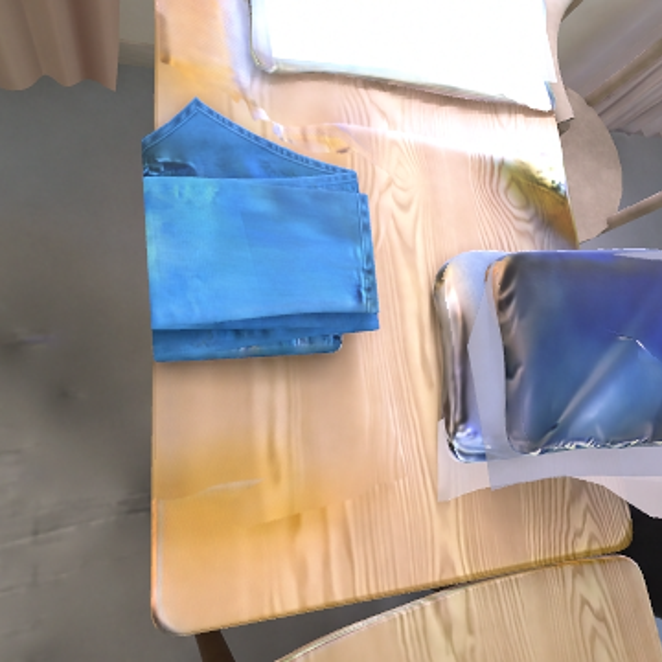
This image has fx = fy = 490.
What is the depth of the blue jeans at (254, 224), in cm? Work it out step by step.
Actual span ~ 23.7 cm
Edge pixels: (145, 231), (369, 218)
Apparent span = sqrt((369 - 145)**2 + (231 - 218)**2) = 224 px
Distance from the camera = focal length * actual span / apparent span = 490 * 23.7 / 224 = 51.8 cm
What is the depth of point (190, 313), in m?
0.475
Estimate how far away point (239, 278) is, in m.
0.495
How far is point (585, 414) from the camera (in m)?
0.555
